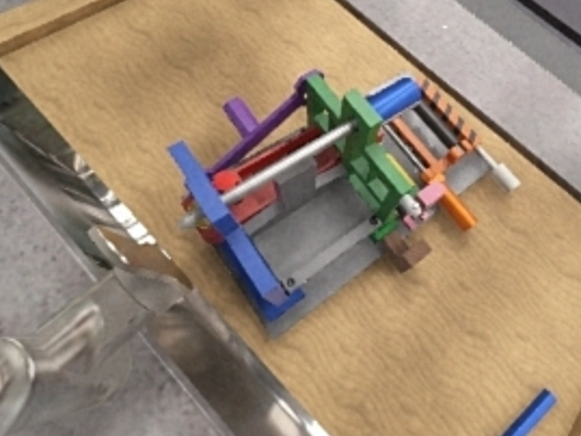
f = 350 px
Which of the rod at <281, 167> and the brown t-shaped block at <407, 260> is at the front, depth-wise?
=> the rod
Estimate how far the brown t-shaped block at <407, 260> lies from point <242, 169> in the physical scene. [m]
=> 0.143m
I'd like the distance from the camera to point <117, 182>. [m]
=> 0.350m
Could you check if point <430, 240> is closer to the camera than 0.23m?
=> nope
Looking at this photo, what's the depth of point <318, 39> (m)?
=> 0.383m
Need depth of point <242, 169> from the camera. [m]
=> 0.279m
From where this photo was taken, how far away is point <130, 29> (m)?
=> 0.400m
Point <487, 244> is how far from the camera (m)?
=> 0.302m
